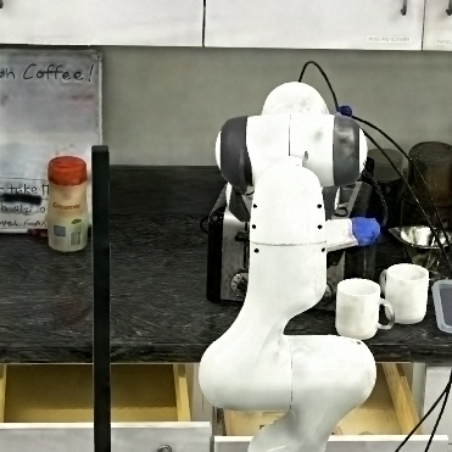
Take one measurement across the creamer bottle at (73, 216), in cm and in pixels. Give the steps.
Actual size ≈ 7.8 cm
Edge pixels: (47, 216), (88, 216)
Size in pixels = 88 - 47 = 41 px
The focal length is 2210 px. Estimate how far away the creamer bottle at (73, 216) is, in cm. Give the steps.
Depth = focal length × actual size / size in pixels = 2210 × 7.8 / 41 = 420.4 cm
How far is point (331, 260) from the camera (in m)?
3.848
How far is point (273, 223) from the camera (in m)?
3.118
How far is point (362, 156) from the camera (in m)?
3.207
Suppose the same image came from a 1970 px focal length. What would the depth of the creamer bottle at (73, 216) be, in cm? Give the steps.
Depth = focal length × actual size / size in pixels = 1970 × 7.8 / 41 = 374.8 cm
